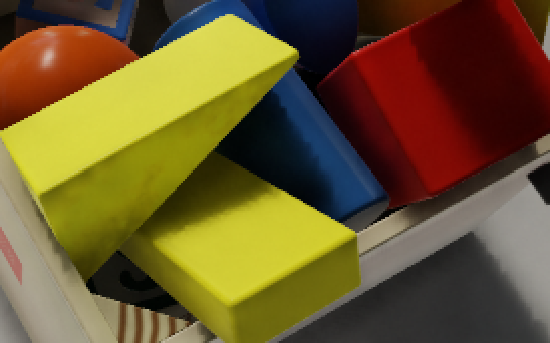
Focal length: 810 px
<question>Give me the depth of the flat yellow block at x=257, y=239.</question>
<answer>The flat yellow block at x=257, y=239 is at a depth of 15.1 cm.</answer>
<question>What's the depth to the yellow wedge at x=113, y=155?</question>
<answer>The depth at the yellow wedge at x=113, y=155 is 14.9 cm.</answer>
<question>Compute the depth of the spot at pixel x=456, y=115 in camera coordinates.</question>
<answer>The picture puts the spot at pixel x=456, y=115 at a depth of 17.2 cm.</answer>
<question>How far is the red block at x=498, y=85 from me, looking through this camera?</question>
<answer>From the look of it, the red block at x=498, y=85 is 17.6 cm from the camera.</answer>
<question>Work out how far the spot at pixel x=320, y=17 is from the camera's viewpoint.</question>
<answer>The camera sees the spot at pixel x=320, y=17 at a depth of 19.3 cm.</answer>
